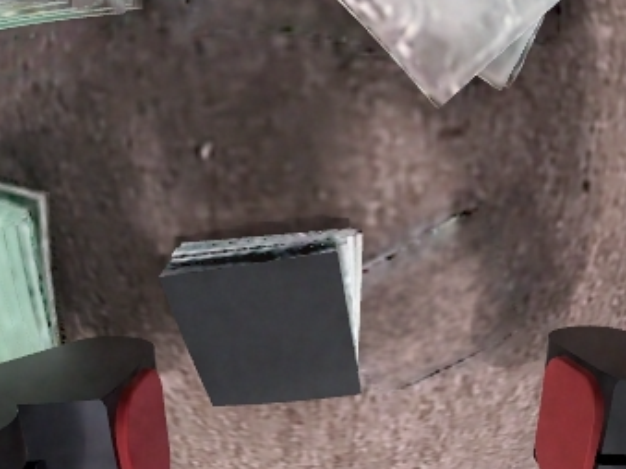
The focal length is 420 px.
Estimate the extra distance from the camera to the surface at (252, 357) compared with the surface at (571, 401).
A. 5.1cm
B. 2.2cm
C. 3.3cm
C
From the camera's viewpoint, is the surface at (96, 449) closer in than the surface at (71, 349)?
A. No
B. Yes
B
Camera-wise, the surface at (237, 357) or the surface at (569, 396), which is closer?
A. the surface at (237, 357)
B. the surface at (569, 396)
B
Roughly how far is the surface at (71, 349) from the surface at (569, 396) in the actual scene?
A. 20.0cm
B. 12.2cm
B
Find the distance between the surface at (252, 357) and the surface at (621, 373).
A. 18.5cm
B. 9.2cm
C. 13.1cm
B
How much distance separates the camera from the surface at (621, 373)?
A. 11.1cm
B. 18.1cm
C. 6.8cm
C
